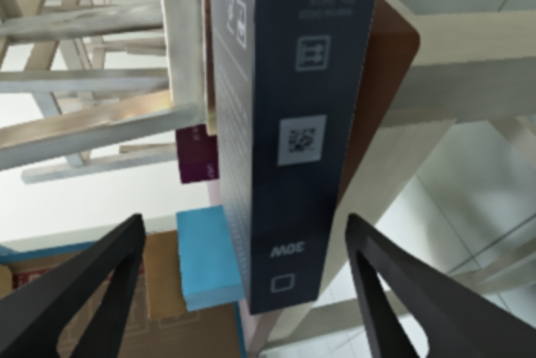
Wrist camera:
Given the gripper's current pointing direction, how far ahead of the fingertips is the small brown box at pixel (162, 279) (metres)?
It's 0.109 metres.
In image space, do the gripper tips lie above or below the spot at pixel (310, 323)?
In the image, the gripper tips are above the spot at pixel (310, 323).
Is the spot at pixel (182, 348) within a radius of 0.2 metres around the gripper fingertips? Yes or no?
no
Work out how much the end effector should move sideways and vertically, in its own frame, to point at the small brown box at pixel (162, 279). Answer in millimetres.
Shift 85 millimetres to the left and 183 millimetres down.
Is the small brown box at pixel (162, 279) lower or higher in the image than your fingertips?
In the image, the small brown box at pixel (162, 279) appears lower than the fingertips.
